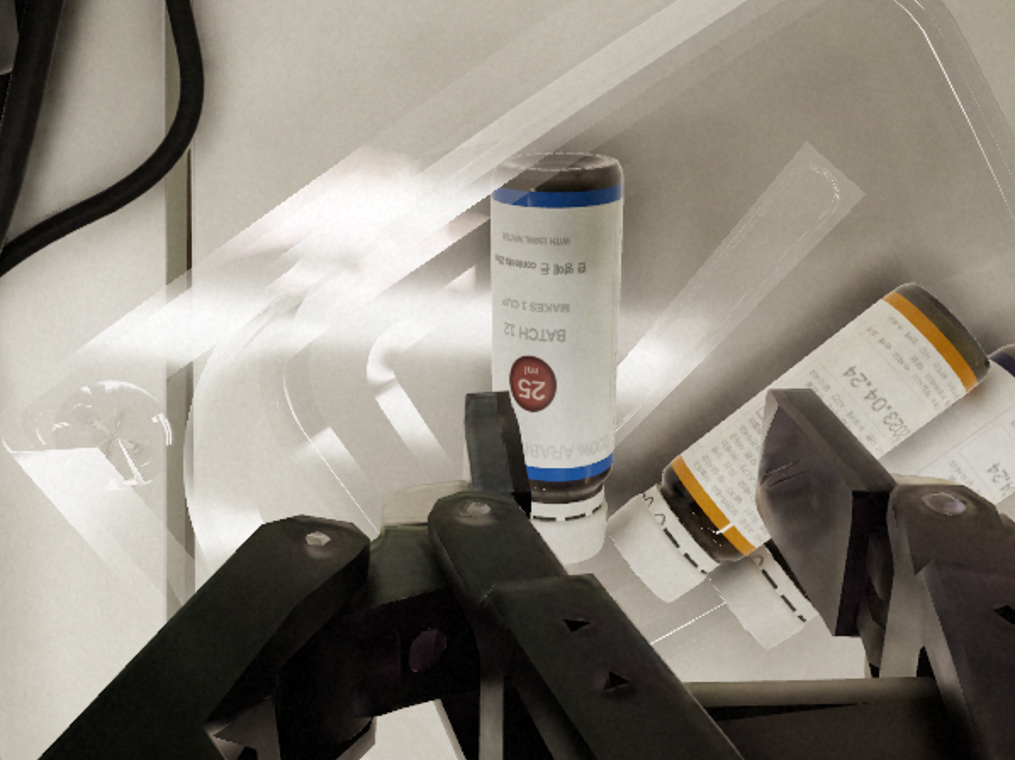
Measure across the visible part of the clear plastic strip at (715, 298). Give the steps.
True size ≈ 1.4 cm
Opposite edges: (692, 277), (741, 321)
Apparent size = √((741 - 692)² + (321 - 277)²) = 66 px
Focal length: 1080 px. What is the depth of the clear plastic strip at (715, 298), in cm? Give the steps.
Distance = focal length × true size / apparent size = 1080 × 1.4 / 66 = 22.9 cm
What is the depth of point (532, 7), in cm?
20.0
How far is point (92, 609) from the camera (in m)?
0.24
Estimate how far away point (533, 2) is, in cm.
20.0
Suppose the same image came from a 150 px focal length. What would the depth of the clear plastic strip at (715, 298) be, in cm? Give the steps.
Distance = focal length × true size / apparent size = 150 × 1.4 / 66 = 3.2 cm
